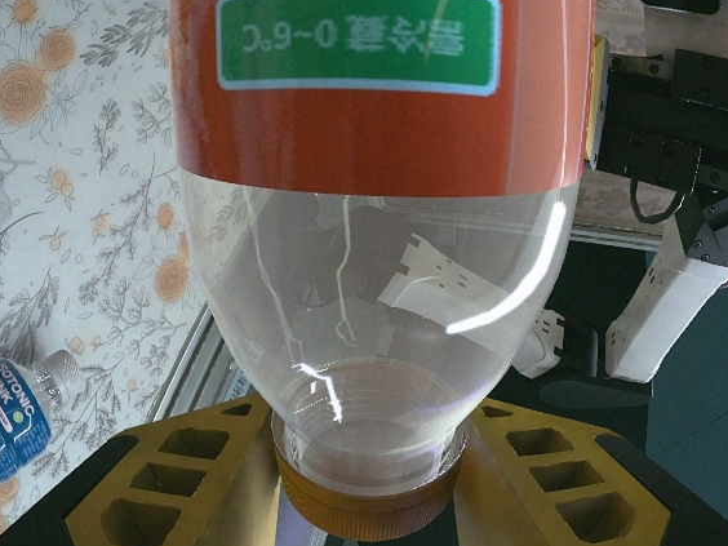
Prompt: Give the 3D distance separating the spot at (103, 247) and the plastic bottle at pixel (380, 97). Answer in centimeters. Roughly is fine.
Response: about 31 centimeters

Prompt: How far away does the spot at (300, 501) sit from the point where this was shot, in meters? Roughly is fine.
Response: about 0.07 meters

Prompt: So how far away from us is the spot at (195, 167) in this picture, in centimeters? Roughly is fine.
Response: about 4 centimeters

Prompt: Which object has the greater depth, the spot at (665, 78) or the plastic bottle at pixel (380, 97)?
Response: the spot at (665, 78)

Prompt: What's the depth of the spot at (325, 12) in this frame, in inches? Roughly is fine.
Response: about 1 inch

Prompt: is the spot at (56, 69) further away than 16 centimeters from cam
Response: yes

